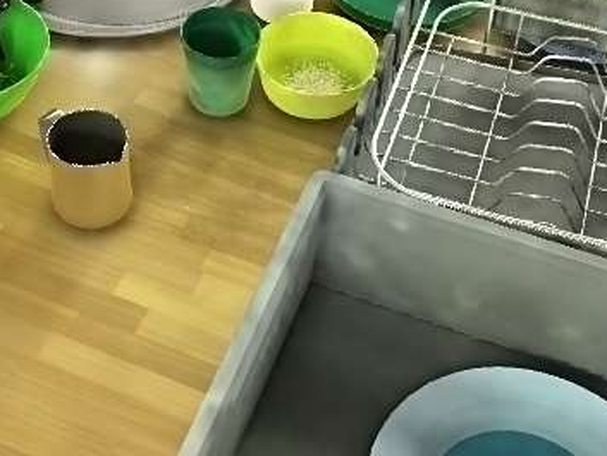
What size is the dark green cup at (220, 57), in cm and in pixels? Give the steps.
True size ≈ 10.3 cm
Edge pixels: (220, 7), (220, 117)
Size in the image = 117 - 7 = 110 px
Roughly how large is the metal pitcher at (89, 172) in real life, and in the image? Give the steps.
True size ≈ 10.2 cm
Edge pixels: (79, 110), (99, 226)
Size in the image = √((99 - 79)² + (226 - 110)²) = 118 px
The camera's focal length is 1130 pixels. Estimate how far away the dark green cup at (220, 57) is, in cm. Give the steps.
Depth = focal length · true size / size in the image = 1130 · 10.3 / 110 = 105.8 cm
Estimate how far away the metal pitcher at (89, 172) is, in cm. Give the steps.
Depth = focal length · true size / size in the image = 1130 · 10.2 / 118 = 97.7 cm
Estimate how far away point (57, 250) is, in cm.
97.0
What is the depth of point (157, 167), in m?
1.039
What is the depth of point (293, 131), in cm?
107.7
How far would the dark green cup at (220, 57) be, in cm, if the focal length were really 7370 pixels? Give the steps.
Depth = focal length · true size / size in the image = 7370 · 10.3 / 110 = 690.1 cm
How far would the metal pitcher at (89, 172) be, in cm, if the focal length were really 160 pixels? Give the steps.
Depth = focal length · true size / size in the image = 160 · 10.2 / 118 = 13.8 cm
